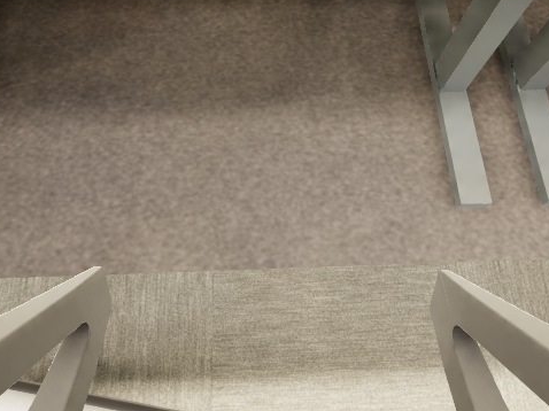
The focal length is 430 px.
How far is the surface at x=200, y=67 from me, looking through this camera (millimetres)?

1088 millimetres

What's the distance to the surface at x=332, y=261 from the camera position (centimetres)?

93 centimetres

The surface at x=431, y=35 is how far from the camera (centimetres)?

109 centimetres

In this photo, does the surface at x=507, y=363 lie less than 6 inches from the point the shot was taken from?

Yes

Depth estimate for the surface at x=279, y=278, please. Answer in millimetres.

917 millimetres

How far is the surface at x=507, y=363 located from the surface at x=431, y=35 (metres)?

1.17 metres

